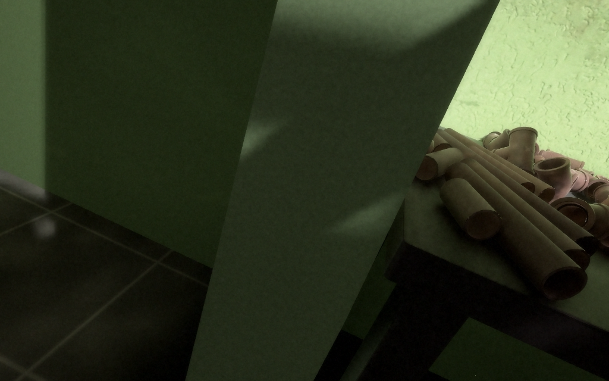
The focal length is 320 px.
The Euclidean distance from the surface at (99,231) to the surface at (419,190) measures 118 cm.
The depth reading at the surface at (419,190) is 30 cm.
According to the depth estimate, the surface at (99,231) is 113 cm from the camera.
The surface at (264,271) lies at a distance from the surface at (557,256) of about 20 cm.
